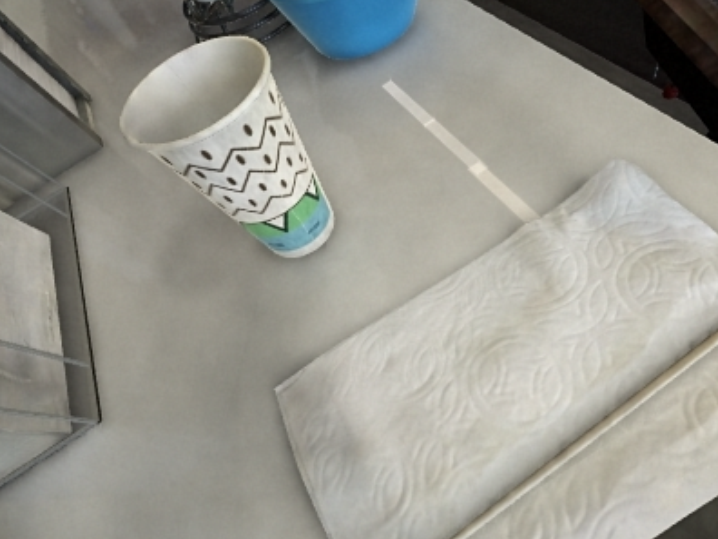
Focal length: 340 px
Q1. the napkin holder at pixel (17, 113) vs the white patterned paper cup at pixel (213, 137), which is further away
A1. napkin holder

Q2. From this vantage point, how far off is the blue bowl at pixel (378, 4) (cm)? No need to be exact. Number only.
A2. 36

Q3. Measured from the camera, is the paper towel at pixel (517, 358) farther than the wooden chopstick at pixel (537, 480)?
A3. Yes

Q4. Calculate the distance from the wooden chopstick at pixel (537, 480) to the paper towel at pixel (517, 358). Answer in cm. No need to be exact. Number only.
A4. 7

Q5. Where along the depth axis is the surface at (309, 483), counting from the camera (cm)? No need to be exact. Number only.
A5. 18

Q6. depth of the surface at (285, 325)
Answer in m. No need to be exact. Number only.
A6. 0.26

